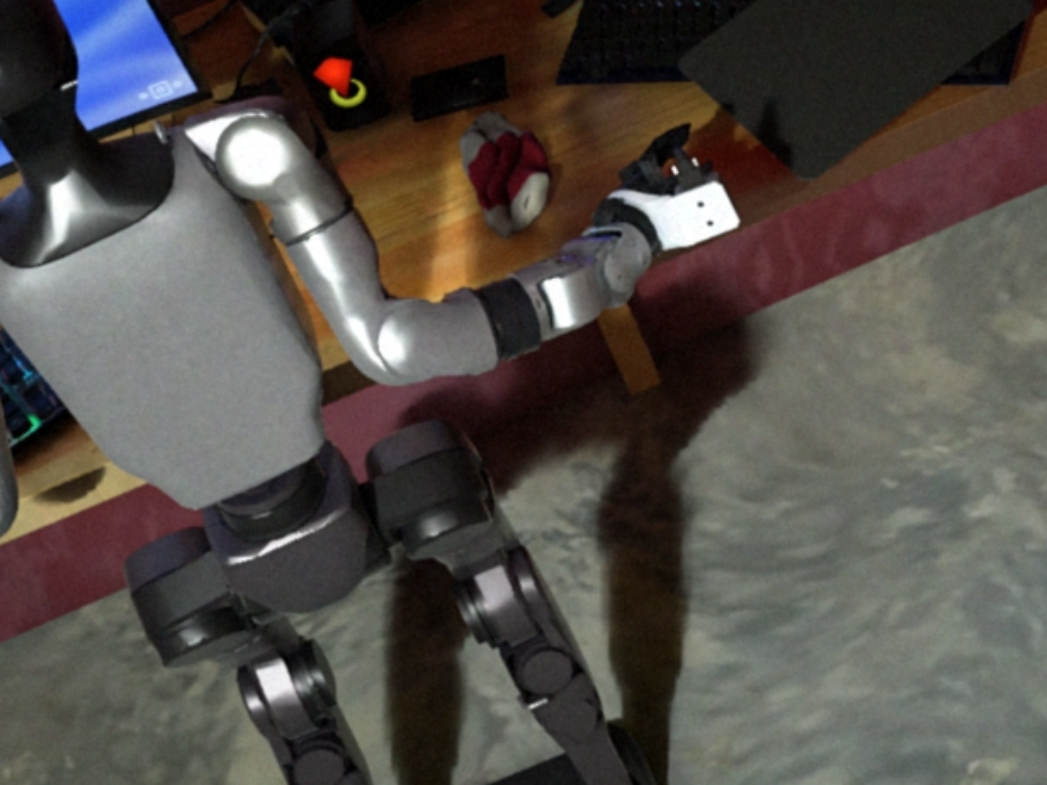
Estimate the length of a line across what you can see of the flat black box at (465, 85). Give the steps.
Real span ~ 9.7 cm
Opposite edges: (409, 101), (507, 75)
Span in pixels = sqrt((507 - 409)**2 + (101 - 75)**2) = 101 px
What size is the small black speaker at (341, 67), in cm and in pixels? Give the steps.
Real span ~ 12.1 cm
Opposite edges: (312, 8), (369, 123)
Span in pixels = sqrt((369 - 312)**2 + (123 - 8)**2) = 128 px
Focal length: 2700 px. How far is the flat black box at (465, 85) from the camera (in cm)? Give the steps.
Depth = focal length * real span / span in pixels = 2700 * 9.7 / 101 = 259.3 cm
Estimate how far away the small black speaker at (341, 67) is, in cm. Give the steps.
Depth = focal length * real span / span in pixels = 2700 * 12.1 / 128 = 255.2 cm
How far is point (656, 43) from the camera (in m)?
2.52
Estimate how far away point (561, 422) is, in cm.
329.3
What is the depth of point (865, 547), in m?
3.04
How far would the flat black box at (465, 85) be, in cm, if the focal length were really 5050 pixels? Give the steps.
Depth = focal length * real span / span in pixels = 5050 * 9.7 / 101 = 485.0 cm
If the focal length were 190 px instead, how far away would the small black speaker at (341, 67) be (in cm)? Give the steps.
Depth = focal length * real span / span in pixels = 190 * 12.1 / 128 = 18.0 cm
